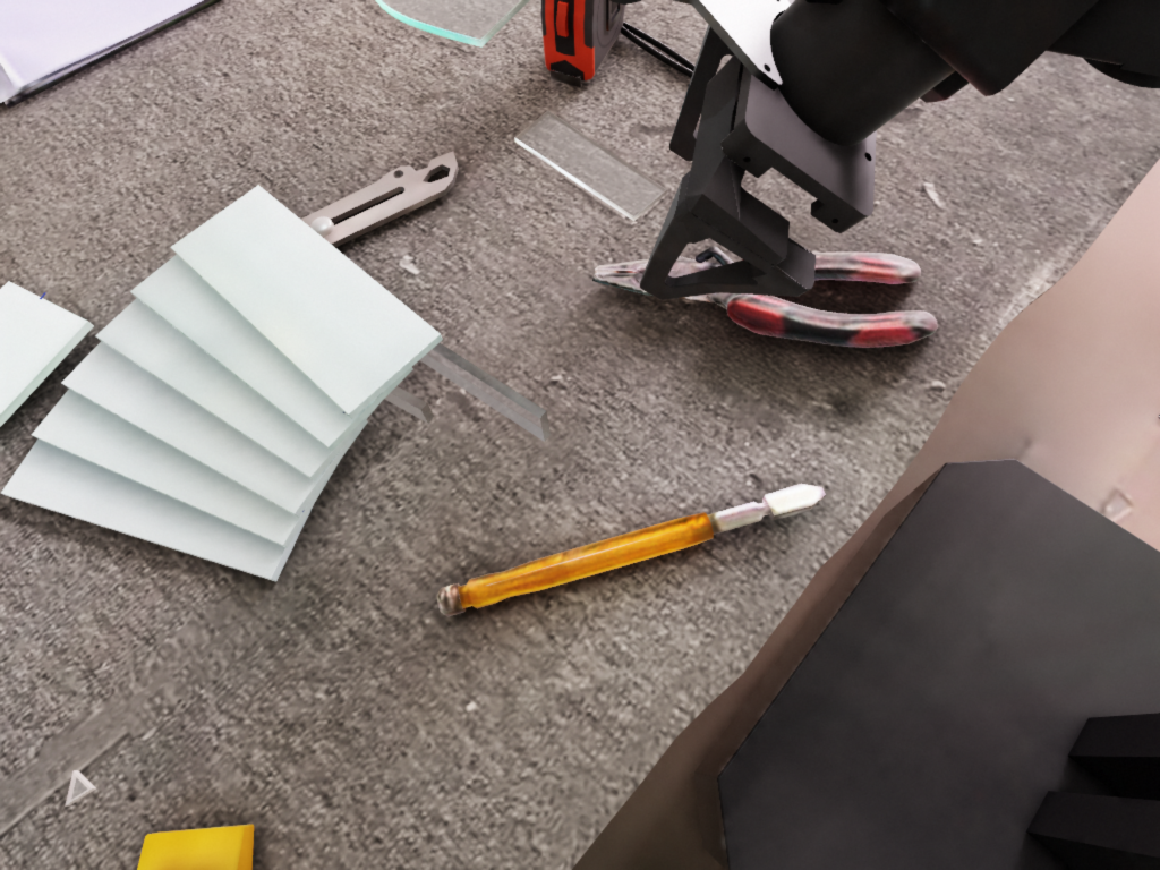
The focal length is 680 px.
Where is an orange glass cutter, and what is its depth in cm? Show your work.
Location: (574, 566)
Edges: (459, 597), (823, 491)
Span in the image = sqrt((823 - 459)^2 + (597 - 491)^2) = 379 px
Physical span ≈ 17.4 cm
Depth = focal length * physical span / span in the image = 680 * 17.4 / 379 = 31.2 cm
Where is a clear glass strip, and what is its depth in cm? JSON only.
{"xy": [471, 383], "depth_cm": 34.3}
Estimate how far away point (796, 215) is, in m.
0.402
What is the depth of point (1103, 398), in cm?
115.8
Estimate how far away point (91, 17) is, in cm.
48.9
